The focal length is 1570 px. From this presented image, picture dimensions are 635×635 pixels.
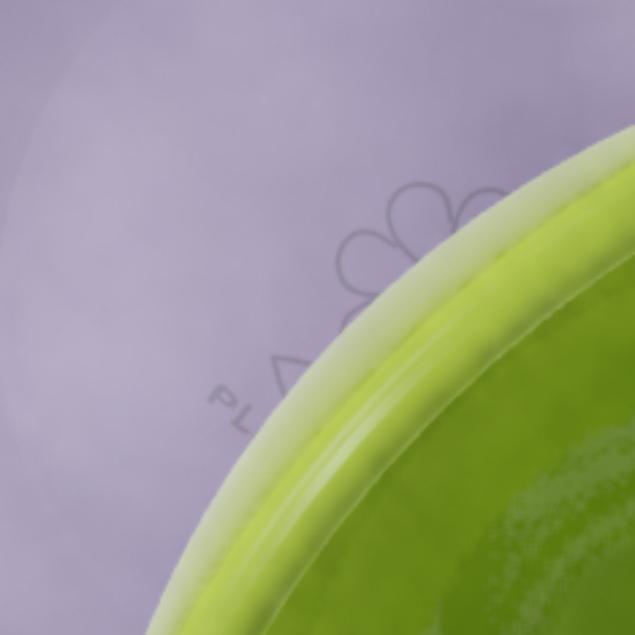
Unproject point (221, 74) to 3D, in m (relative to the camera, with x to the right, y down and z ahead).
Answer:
(-0.012, -0.031, 0.202)

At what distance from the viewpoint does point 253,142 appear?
0.669 feet

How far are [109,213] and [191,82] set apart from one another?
0.76 inches

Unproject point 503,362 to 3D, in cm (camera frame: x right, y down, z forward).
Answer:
(1.4, 0.3, 12.0)

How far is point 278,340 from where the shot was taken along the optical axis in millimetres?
208

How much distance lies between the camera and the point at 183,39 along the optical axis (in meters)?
0.200

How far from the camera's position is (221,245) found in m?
0.205

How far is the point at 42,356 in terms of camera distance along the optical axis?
0.660 ft

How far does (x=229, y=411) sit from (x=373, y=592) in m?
0.085

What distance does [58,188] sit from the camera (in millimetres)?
199

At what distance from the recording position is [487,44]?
0.209 meters

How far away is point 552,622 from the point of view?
13.3cm

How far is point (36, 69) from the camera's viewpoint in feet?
0.644

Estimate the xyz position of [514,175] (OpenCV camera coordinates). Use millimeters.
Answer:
(26, -19, 212)

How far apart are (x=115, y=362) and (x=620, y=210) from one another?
0.139m
